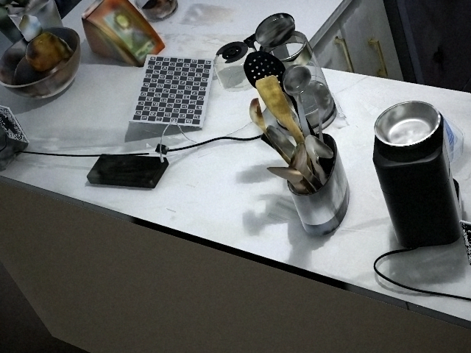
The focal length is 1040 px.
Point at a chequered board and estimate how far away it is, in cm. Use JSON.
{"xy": [179, 94], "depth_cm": 286.3}
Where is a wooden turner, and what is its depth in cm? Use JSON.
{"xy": [281, 109], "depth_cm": 235.1}
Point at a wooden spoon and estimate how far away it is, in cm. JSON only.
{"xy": [257, 115], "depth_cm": 226.8}
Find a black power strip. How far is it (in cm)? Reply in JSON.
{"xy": [104, 170], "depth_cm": 273.1}
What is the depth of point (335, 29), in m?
3.045
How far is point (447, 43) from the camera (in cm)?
348.5
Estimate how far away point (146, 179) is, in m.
2.651
